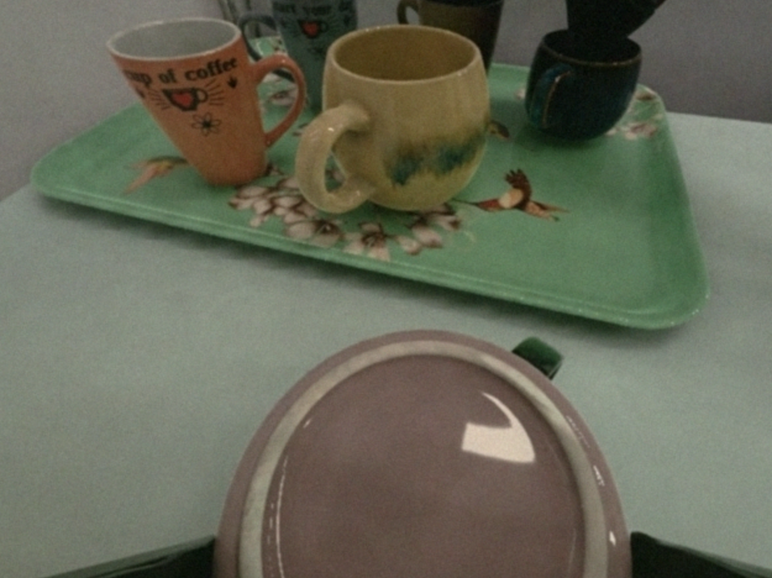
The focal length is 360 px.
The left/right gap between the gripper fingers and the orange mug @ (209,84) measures 13 centimeters left.
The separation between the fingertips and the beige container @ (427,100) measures 18 centimeters.
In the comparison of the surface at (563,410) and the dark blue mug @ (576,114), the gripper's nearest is the surface at (563,410).
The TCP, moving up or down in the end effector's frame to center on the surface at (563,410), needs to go 2 centimeters up.
